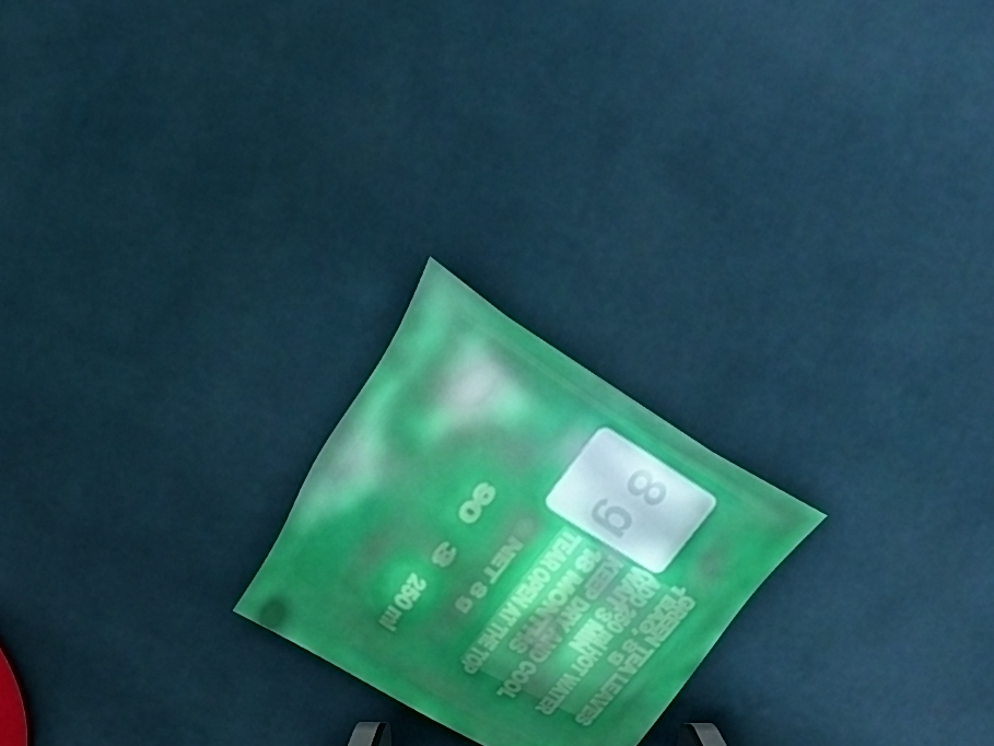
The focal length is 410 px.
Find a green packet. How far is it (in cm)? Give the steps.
Pixel: (574, 532)
Endpoints: (331, 433), (694, 670)
Span in the image = √((694 - 331)² + (670 - 433)²) = 434 px
True span ≈ 9.7 cm
Distance = focal length · true span / span in the image = 410 · 9.7 / 434 = 9.2 cm
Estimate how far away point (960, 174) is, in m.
0.083
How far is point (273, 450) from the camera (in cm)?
9.3
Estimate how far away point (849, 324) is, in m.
0.088
